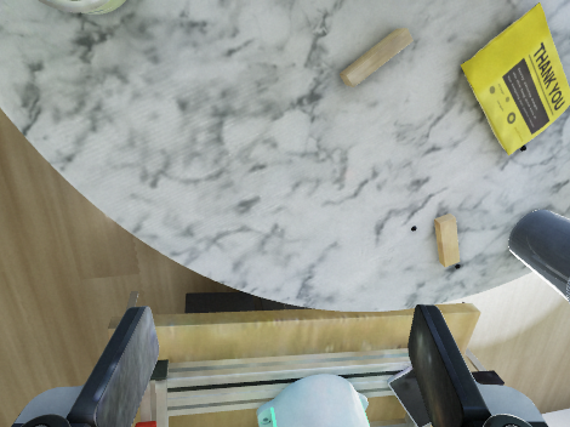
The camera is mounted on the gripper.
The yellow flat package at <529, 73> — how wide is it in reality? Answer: 10.1cm
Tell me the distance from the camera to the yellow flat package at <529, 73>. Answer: 43.5cm
